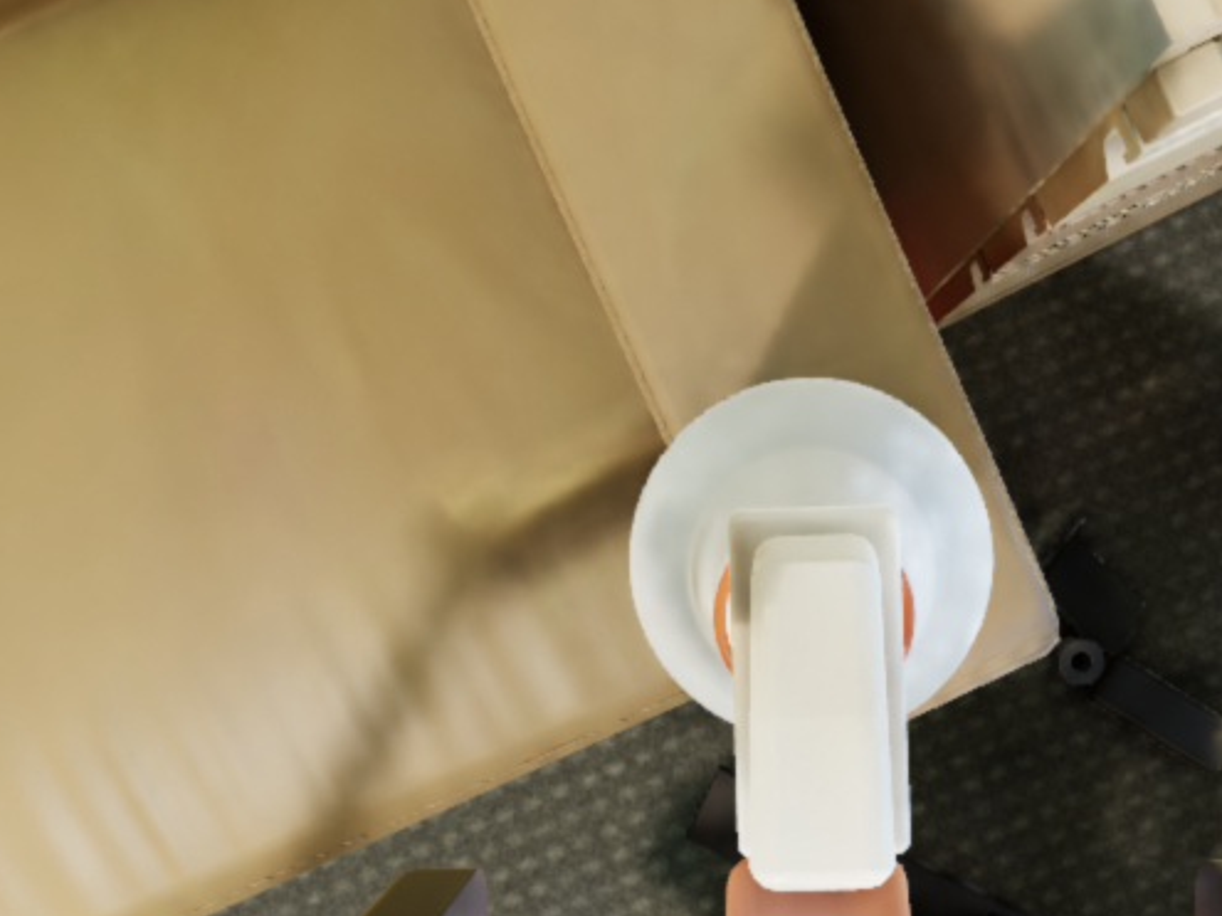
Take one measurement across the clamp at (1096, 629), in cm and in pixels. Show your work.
True size ~ 24.1 cm
Opposite edges: (1042, 555), (1196, 767)
Apparent size = sqrt((1196 - 1042)**2 + (767 - 555)**2) = 262 px
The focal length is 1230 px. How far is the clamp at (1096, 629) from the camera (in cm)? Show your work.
Depth = focal length * true size / apparent size = 1230 * 24.1 / 262 = 113.1 cm
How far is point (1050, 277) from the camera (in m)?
1.136
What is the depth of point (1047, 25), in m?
0.481
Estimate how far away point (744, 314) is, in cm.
43.0
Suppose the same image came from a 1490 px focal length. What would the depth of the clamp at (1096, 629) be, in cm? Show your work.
Depth = focal length * true size / apparent size = 1490 * 24.1 / 262 = 137.1 cm
